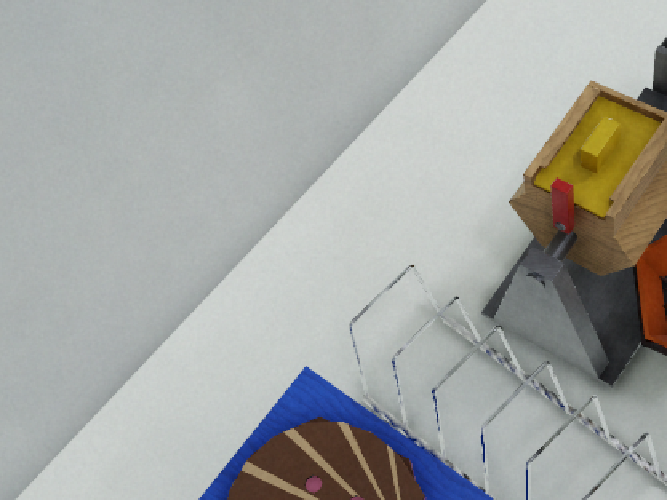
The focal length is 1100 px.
**Say the depth of the lid near (594, 184). [centimetres] A rough figure will do. Leave out the unit.**
65

**distance camera the spot at (259, 457)
[centimetres] A rough figure will do. Leave out the unit.**
64

**Compare the spot at (583, 213) with the spot at (338, 75): which one is closer to the camera?**
spot at (583, 213)

**Find the real distance, not the image one, between the lid near (594, 184) and the spot at (618, 436). [centimetres] A rough figure will do. Leave out the unit.**
19

**Which of the spot at (167, 420) or the spot at (295, 476) is the shorter distance from the camera?**
spot at (295, 476)

**Compute the depth of the wooden container near (587, 264) in camera coordinates. [centimetres] A rough figure will do. Leave out the unit.**
70

**I want to know how far the spot at (618, 436) is from the camera. [centimetres] A rough figure will do. Leave out the unit.**
74

**In this picture, how far from the camera is the spot at (320, 385) (centimetres)? A rough figure will do. Leave out the unit.**
67

